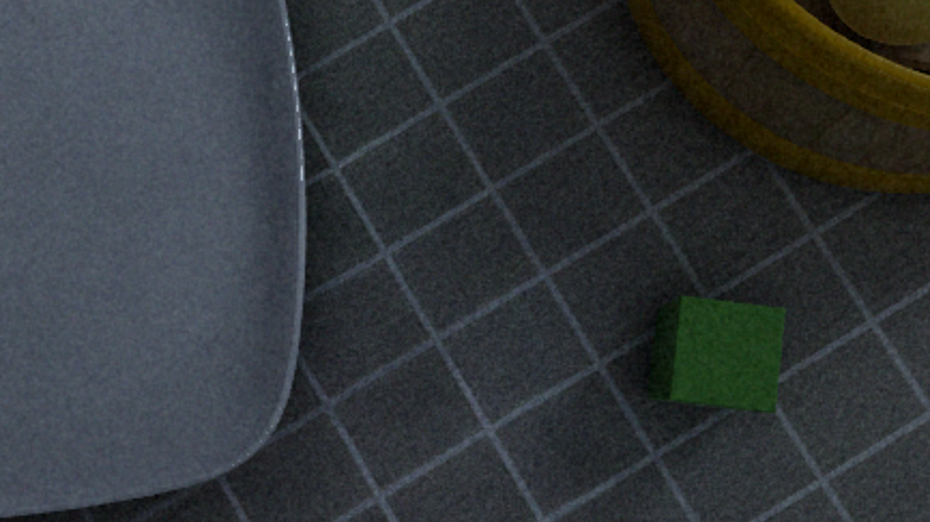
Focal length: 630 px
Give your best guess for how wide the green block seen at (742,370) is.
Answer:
Around 4.2 centimeters.
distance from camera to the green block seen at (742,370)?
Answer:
Around 20.1 centimeters.
